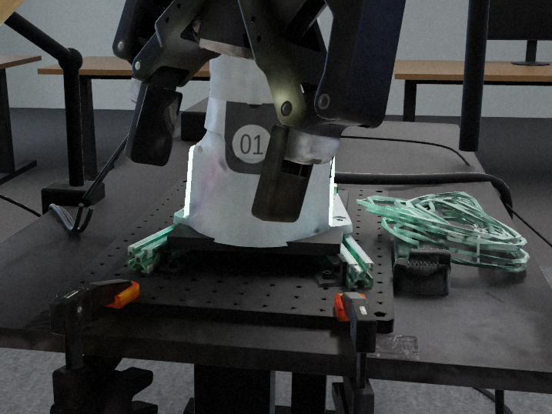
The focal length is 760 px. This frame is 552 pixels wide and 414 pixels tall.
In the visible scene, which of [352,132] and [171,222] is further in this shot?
[352,132]

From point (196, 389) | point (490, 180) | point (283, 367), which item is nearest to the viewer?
point (283, 367)

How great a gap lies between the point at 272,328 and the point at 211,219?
148mm

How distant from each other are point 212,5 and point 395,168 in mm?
981

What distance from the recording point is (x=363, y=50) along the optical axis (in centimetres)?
26.9

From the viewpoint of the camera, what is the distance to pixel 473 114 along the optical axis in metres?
1.257

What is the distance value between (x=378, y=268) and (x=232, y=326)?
0.610ft

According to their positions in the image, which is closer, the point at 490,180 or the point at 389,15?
the point at 389,15

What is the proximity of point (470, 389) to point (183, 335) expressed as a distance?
1635 mm

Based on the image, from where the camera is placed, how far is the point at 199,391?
72.4cm

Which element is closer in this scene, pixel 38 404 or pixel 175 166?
pixel 175 166

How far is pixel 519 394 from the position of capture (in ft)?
6.818

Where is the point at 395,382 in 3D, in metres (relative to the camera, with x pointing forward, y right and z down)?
(2.138, 0.337, 0.496)

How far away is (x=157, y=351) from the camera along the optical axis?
63.2 cm

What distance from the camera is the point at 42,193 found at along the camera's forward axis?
1011 millimetres

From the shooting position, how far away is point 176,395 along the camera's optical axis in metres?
2.069

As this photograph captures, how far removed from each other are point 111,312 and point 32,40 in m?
0.403

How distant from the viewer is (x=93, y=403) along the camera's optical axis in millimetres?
641

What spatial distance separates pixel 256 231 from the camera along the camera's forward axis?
2.406ft

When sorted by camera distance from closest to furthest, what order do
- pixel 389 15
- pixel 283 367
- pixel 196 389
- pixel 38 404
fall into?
pixel 389 15 → pixel 283 367 → pixel 196 389 → pixel 38 404

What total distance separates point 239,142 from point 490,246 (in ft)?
0.886

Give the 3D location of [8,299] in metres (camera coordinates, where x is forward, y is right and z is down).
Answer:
(0.705, -0.249, 0.086)

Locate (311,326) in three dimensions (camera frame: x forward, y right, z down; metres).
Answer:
(0.657, 0.031, 0.104)
